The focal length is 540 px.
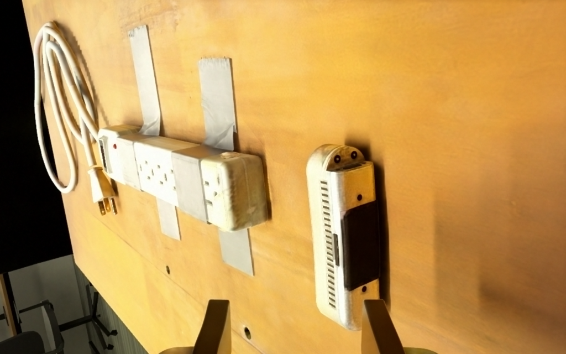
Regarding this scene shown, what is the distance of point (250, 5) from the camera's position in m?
0.302

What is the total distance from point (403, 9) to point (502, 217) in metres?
0.087

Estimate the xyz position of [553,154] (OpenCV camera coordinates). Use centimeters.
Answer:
(8.6, -0.7, 17.0)

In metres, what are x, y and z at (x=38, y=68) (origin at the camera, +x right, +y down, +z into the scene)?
(-0.385, -0.171, 0.847)

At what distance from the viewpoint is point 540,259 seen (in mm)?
182

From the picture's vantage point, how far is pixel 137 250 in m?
0.613

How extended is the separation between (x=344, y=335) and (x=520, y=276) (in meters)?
0.125

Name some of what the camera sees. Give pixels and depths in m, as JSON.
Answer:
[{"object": "duct tape", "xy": [126, 164], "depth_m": 0.471}]

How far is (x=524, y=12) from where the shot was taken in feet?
0.552

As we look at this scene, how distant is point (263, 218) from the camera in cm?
33.1

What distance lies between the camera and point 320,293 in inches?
10.18

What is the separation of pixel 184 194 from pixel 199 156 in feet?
0.123

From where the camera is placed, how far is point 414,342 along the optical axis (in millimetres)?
246

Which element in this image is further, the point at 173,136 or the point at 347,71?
the point at 173,136

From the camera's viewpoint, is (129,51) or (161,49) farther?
(129,51)

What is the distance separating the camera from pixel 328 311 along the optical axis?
255 millimetres

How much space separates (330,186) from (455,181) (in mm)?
53
